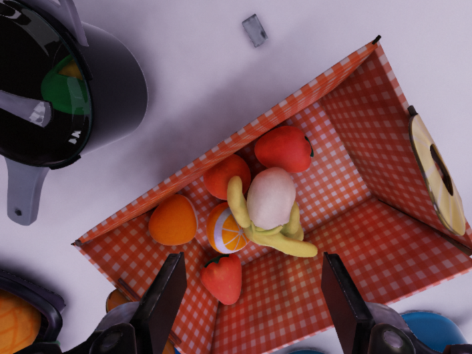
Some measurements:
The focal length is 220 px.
How far does the hand need to go straight ahead to be even with the plush orange @ <181, 225>? Round it.

roughly 9 cm

How far does the hand need to go straight ahead to be even with the black tray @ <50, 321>? Round it.

roughly 12 cm

How far does the hand need to go straight ahead to be even with the strawberry @ <226, 280>? Round it.

roughly 9 cm

How far does the hand need to go straight ahead to be even with the black pot @ <124, 80>? Round it.

roughly 9 cm

How far does the hand need to go straight ahead to be even with the small grey block? Round it.

roughly 13 cm

How far does the hand need to go straight ahead to be even with the banana toy @ <271, 191>? Round it.

roughly 6 cm

